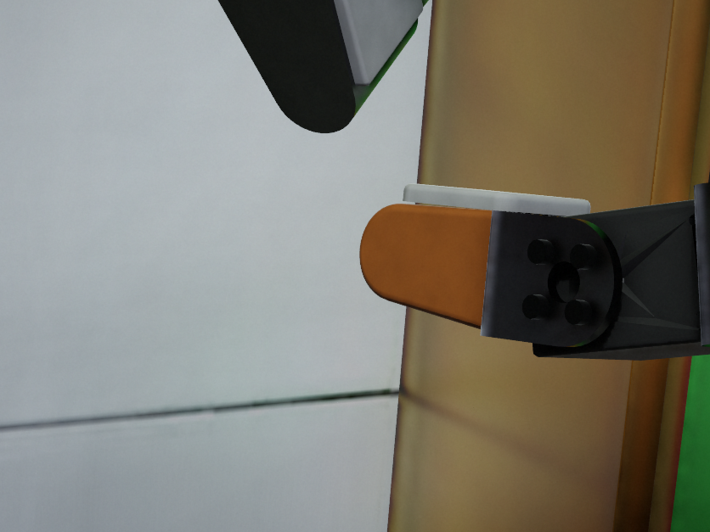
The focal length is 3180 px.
Input: The spot at (185, 211) is how far from the camera, in mm? Number only.
Output: 1059
Input: Distance from the spot at (395, 281) to the spot at (279, 507), in mm? Number only.
Output: 610
Input: How far does the spot at (377, 308) sit from the spot at (16, 345), in mm? Number only.
Output: 127
